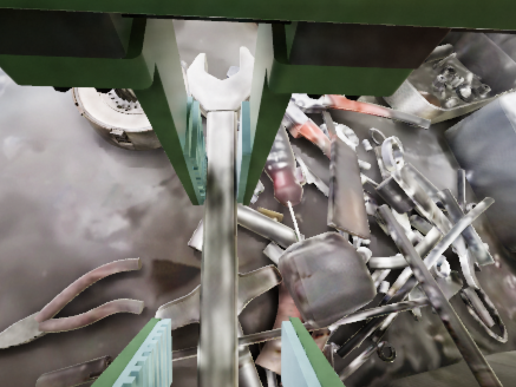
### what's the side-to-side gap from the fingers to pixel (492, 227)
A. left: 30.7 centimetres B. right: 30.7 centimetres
B

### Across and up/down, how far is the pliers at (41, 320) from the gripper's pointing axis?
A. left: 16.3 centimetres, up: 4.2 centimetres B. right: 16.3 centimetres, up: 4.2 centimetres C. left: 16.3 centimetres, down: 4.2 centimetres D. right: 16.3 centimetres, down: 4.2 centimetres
C

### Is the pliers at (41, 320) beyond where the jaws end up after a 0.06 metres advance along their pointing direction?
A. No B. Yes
B

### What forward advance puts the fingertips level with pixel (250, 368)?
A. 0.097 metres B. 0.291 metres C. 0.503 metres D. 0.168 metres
A

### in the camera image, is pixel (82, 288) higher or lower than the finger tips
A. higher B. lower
A

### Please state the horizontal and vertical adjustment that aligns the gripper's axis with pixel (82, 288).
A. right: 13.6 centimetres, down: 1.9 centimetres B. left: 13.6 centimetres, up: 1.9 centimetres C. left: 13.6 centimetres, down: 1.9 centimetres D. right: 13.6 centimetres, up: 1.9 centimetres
C

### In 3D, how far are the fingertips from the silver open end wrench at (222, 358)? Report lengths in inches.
0.4 inches

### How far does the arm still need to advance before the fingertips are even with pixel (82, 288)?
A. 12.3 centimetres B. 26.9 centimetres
A

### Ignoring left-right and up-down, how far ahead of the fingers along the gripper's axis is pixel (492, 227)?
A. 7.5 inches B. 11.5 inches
A

